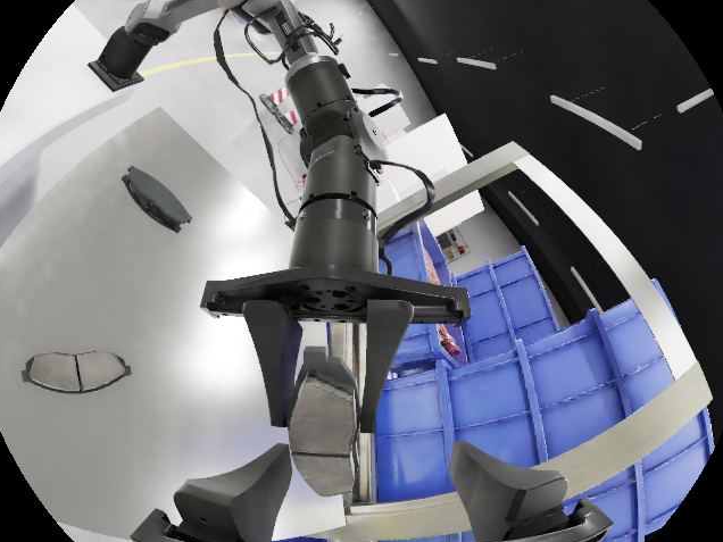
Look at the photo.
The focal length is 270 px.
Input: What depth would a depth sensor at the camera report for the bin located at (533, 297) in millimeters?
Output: 880 millimeters, roughly.
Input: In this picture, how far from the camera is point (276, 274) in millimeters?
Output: Roughly 141 millimeters.
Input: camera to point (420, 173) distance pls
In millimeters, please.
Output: That's 149 millimeters.
